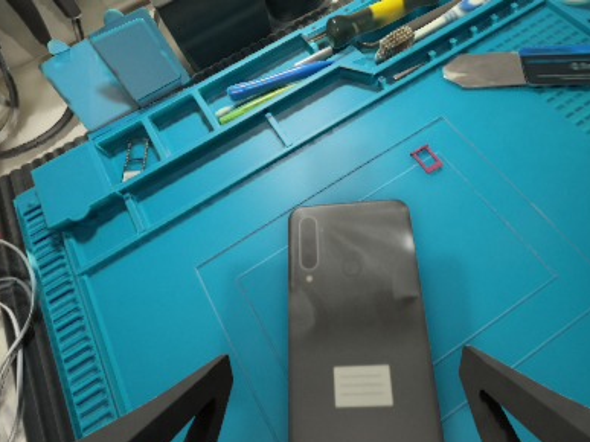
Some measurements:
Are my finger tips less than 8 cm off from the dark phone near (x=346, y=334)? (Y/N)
Y
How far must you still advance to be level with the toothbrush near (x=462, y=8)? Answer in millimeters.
182
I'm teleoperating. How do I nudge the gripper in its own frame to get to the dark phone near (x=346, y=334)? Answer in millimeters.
right: 3, then down: 17, then forward: 37
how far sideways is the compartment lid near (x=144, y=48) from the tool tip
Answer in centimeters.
left: 13.9
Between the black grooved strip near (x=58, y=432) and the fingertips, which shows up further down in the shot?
the black grooved strip near (x=58, y=432)
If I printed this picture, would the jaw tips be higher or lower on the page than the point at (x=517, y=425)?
higher
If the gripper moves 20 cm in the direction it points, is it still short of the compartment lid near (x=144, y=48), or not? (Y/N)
N
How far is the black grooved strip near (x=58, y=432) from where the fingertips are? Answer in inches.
6.9
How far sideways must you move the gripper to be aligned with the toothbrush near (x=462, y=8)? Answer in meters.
right: 0.092
